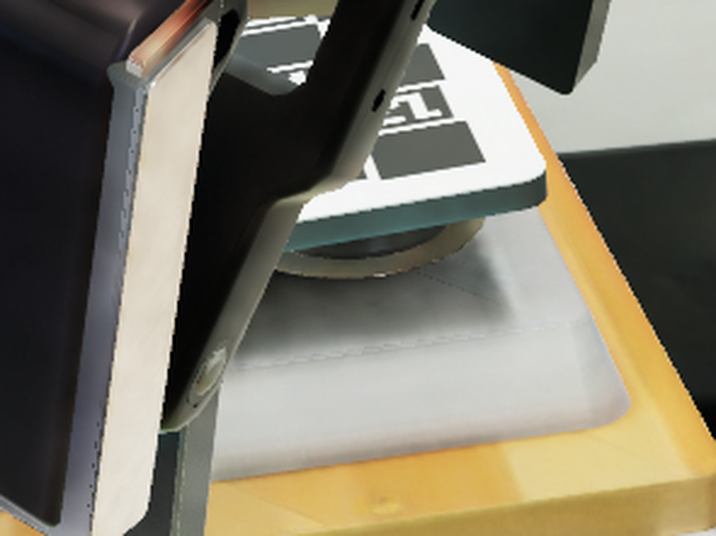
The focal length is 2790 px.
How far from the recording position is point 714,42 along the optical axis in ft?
6.983

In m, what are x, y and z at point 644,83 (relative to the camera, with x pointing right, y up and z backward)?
(0.212, 0.136, -2.068)

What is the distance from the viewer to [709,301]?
141.5 centimetres

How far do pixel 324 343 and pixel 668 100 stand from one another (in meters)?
1.540

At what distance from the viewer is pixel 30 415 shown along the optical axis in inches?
9.16

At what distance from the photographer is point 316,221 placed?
1.642ft

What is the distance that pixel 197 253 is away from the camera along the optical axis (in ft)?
0.831

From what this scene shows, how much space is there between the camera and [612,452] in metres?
0.509

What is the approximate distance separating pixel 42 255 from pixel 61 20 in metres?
0.022

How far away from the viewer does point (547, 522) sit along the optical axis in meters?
0.498

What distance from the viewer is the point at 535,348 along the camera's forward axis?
1.707 feet

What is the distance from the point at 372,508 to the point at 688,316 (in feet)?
3.019

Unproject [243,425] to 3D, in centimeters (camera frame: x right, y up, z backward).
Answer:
(-2.1, -2.9, -51.2)

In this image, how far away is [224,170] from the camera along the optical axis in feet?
0.826

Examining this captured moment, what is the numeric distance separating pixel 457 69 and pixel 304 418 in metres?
0.082

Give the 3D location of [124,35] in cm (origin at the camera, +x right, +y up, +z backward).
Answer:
(-1.7, 1.7, -20.5)

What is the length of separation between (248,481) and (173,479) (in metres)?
0.232

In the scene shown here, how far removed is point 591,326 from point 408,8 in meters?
0.280
